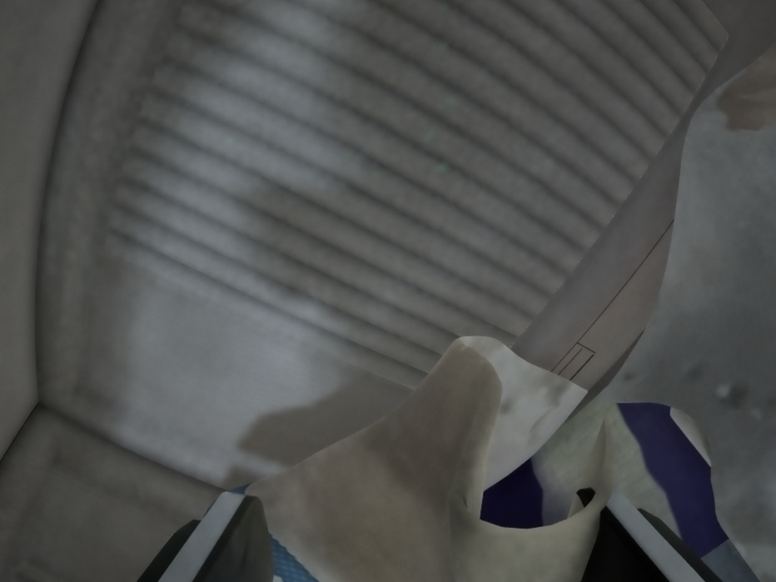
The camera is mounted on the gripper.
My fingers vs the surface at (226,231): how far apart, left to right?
Left 2.7in
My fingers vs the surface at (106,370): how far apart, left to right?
Left 6.0in
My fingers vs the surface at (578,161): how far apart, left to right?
Right 2.3in
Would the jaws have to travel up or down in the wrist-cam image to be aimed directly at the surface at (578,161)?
Up
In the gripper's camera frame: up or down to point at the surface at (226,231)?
Up
